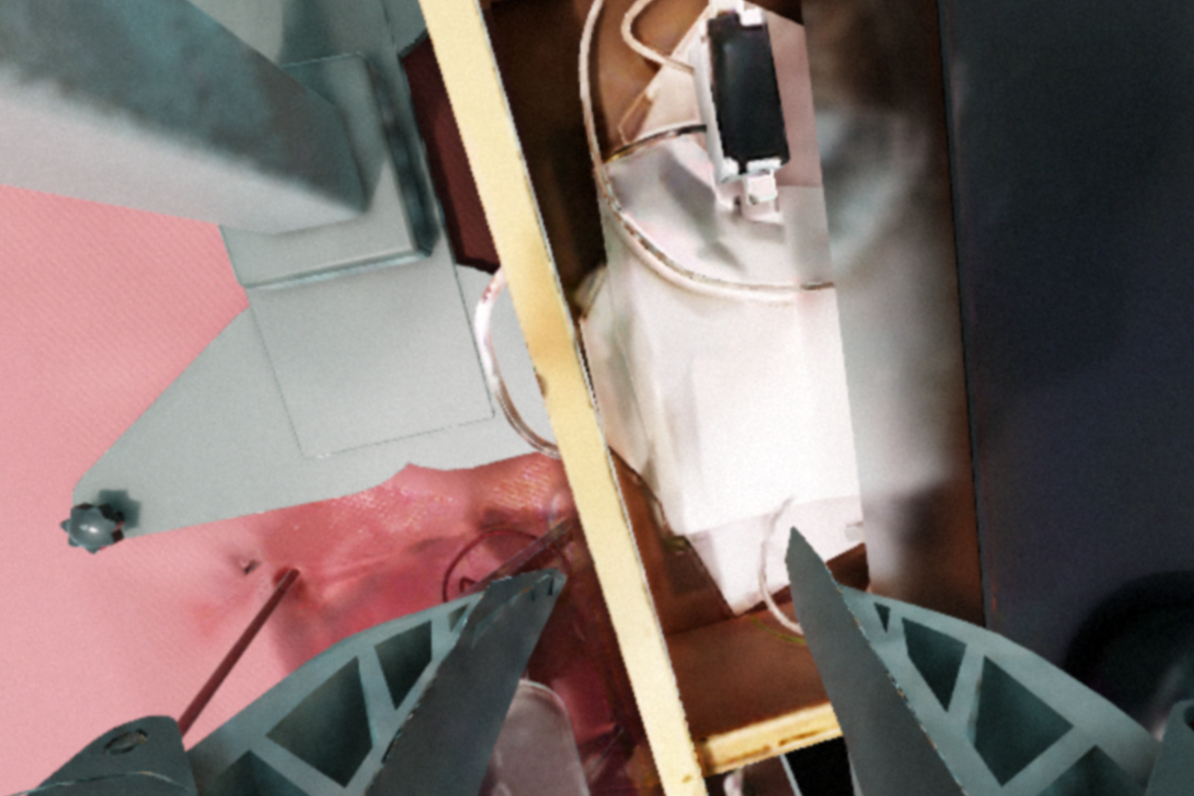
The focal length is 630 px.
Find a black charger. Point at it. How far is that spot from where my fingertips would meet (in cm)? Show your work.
Where the fingertips would meet: pixel (670, 565), depth ~ 12.6 cm
Black charger: pixel (746, 73), depth ~ 25.5 cm
Ahead = object depth - fingertip depth = 25.5 - 12.6 = 12.9 cm
Right of the fingertips ~ 3.3 cm
Down from the fingertips ~ -17.0 cm
Distance = sqrt(ahead**2 + right**2 + down**2) = sqrt(12.9**2 + 3.3**2 + (-17.0)**2) = 21.6 cm
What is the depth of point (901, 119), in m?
0.159
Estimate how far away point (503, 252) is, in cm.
20.0
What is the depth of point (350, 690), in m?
0.081
